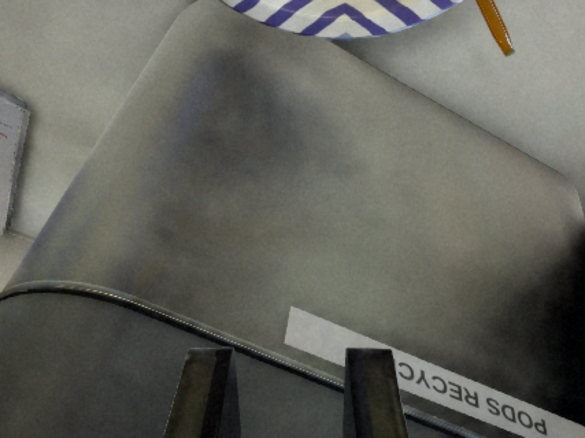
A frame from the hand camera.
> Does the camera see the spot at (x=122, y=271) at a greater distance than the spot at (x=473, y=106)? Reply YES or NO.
NO
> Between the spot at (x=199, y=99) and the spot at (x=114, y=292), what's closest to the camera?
Comparing the spot at (x=199, y=99) with the spot at (x=114, y=292), the nearer to the camera is the spot at (x=114, y=292).
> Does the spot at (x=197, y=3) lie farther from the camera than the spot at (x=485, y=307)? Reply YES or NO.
YES
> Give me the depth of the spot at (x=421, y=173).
The range from the camera to the spot at (x=421, y=173) is 9.0 inches.
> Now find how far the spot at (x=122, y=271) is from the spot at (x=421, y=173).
The real-world distance between the spot at (x=421, y=173) and the spot at (x=122, y=271) is approximately 5.3 inches.
